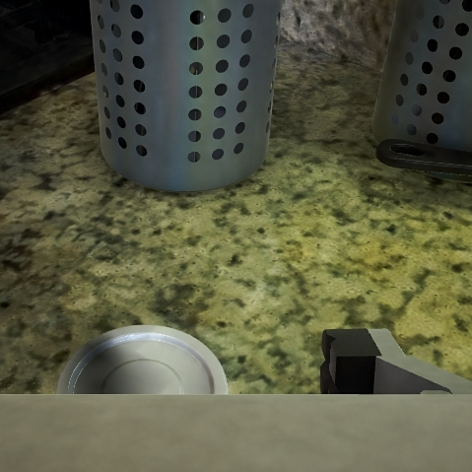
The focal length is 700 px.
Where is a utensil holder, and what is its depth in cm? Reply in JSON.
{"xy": [230, 153], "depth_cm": 44.1}
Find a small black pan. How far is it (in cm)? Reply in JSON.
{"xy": [441, 155], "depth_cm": 44.2}
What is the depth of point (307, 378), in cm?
34.1
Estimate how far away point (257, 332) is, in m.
0.363
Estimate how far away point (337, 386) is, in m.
0.146
